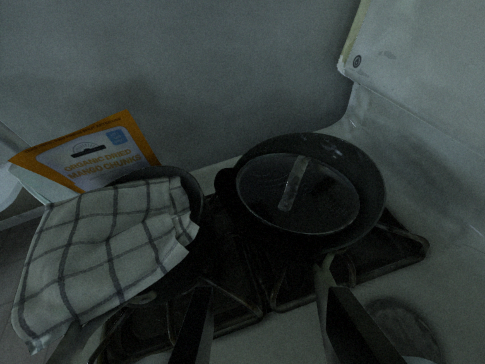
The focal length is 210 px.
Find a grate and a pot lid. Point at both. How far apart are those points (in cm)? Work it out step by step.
Grate: pixel (254, 308), depth ≈ 24.3 cm
Pot lid: pixel (314, 190), depth ≈ 28.0 cm
Offset across the image ≈ 15.7 cm
Depth offset = 28.0 − 24.3 = 3.7 cm
Straight-line distance = √(offset across the image² + depth offset²) = √(15.7² + 3.7²) = 16.1 cm
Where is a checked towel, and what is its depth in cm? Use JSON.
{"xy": [78, 249], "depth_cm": 21.1}
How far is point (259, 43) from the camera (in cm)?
33.9
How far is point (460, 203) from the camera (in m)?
0.281
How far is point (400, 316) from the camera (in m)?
0.235
